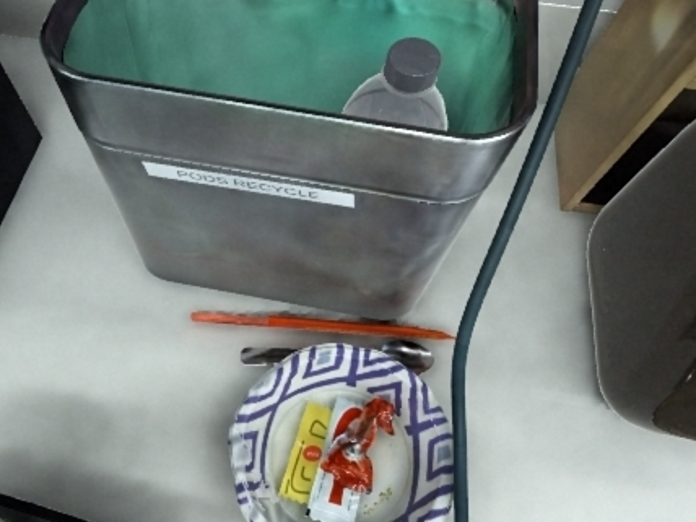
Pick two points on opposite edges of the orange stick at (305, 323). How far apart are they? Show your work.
Actual span ≈ 20.4 cm
Opposite edges: (190, 315), (450, 335)
Span in pixels = √((450 - 190)² + (335 - 315)²) = 261 px
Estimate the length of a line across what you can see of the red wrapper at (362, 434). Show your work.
Actual span ≈ 6.7 cm
Opposite edges: (342, 487), (377, 398)
Span in pixels = √((377 - 342)² + (487 - 398)²) = 96 px
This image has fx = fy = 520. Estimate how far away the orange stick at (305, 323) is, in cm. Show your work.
Depth = focal length × actual span / span in pixels = 520 × 20.4 / 261 = 40.6 cm
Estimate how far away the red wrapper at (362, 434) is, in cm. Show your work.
Depth = focal length × actual span / span in pixels = 520 × 6.7 / 96 = 36.3 cm
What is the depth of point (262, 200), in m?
0.304
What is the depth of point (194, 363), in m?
0.408
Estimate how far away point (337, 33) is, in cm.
34.5
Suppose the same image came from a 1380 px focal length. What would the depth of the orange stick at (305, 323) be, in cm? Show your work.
Depth = focal length × actual span / span in pixels = 1380 × 20.4 / 261 = 107.9 cm
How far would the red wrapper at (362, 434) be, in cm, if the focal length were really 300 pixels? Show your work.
Depth = focal length × actual span / span in pixels = 300 × 6.7 / 96 = 20.9 cm
